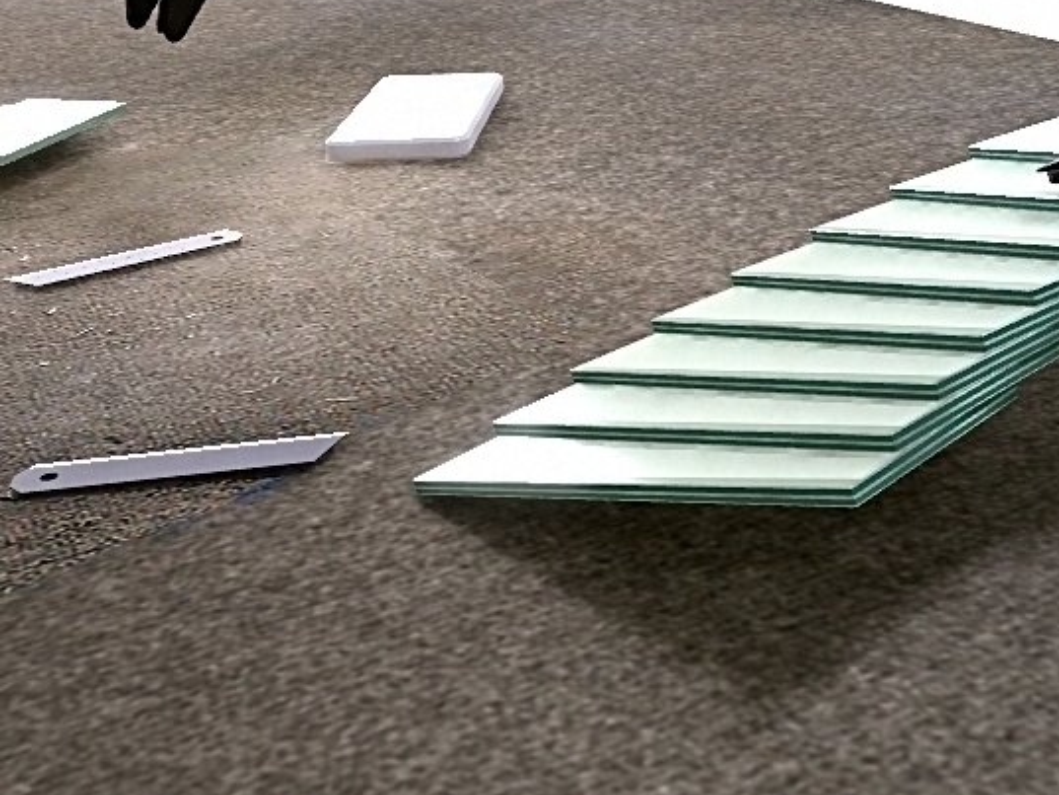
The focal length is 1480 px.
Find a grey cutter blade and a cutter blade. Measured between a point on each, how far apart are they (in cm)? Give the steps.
Grey cutter blade: at (190, 243), depth ≈ 63.6 cm
Cutter blade: at (318, 444), depth ≈ 44.8 cm
Difference across the image ≈ 11.8 cm
Depth difference = 63.6 − 44.8 = 18.8 cm
Distance = √(difference across the image² + depth difference²) = √(11.8² + 18.8²) = 22.2 cm
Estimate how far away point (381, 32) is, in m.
1.077
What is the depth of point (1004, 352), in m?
0.333
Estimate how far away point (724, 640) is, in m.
0.349
